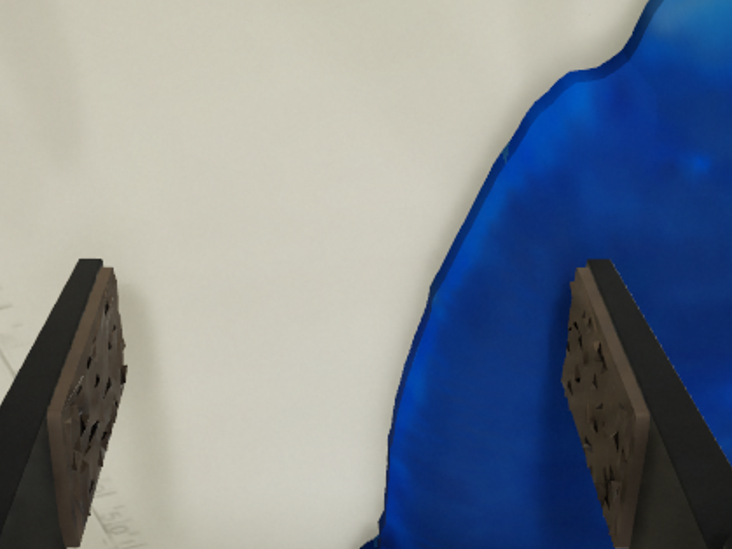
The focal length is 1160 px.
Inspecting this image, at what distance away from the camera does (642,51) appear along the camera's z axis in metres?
0.202

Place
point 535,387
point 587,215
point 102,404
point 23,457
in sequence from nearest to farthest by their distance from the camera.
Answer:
point 23,457, point 102,404, point 587,215, point 535,387

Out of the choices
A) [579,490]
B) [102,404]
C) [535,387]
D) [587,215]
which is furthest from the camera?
[579,490]

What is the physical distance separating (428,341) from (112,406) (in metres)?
0.071

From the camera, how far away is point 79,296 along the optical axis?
0.616ft

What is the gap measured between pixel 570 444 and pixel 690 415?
8.8cm

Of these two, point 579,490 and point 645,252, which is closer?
point 645,252

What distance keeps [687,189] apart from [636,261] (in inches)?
0.66

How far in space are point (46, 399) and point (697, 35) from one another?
12.1cm

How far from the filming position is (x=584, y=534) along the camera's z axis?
267 mm

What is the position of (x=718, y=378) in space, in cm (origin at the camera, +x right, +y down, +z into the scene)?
(7.2, 2.1, 23.9)

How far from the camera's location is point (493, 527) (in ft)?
0.863

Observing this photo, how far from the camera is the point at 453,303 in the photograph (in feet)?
0.758

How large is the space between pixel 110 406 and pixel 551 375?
90mm

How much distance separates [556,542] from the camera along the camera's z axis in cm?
26.8

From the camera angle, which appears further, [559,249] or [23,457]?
[559,249]

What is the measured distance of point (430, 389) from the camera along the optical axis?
0.801 ft

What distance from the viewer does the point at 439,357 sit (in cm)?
23.9

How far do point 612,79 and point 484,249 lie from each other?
40 mm

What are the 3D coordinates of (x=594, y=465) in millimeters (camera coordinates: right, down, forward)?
(36, 31, 186)

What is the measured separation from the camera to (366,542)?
0.939 ft

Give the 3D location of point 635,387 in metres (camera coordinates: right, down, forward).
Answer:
(0.039, 0.016, 0.169)

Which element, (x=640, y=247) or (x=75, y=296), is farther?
(x=640, y=247)
